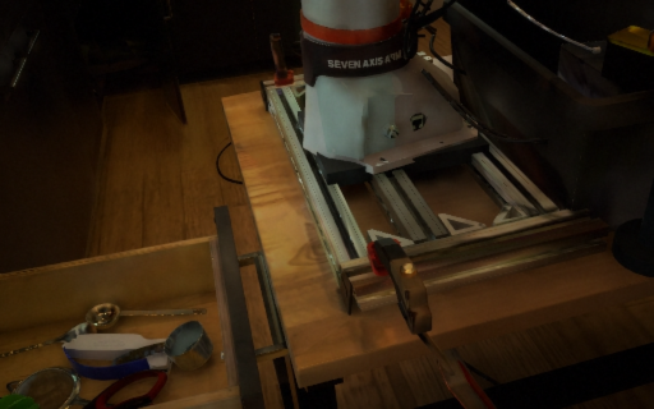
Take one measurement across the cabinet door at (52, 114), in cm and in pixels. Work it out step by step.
Actual size ≈ 61.5 cm
Edges: (21, 19), (89, 224)
Size in pixels = √((89 − 21)² + (224 − 19)²) = 216 px
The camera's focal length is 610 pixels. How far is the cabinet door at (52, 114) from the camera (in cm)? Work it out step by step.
Depth = focal length × actual size / size in pixels = 610 × 61.5 / 216 = 173.7 cm
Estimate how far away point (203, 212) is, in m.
2.06
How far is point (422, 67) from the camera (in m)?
0.71
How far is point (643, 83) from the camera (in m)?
0.64
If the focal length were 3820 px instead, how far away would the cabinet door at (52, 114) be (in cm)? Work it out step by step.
Depth = focal length × actual size / size in pixels = 3820 × 61.5 / 216 = 1087.6 cm
